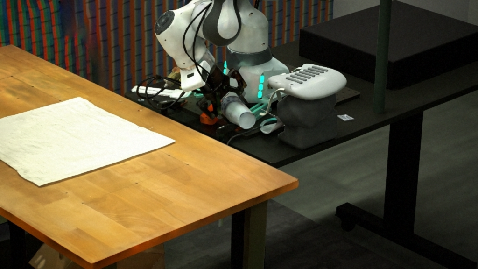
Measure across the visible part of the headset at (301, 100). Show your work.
Physical span ≈ 22.2 cm
Edges: (293, 146), (309, 64)
Span in the image = √((309 − 293)² + (146 − 64)²) = 84 px
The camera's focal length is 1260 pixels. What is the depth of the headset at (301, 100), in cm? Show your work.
Distance from the camera = focal length × physical span / span in the image = 1260 × 22.2 / 84 = 333.0 cm
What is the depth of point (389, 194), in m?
4.19
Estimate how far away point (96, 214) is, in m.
2.75
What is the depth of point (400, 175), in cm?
412.8
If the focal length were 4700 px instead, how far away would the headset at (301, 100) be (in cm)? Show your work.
Distance from the camera = focal length × physical span / span in the image = 4700 × 22.2 / 84 = 1242.1 cm
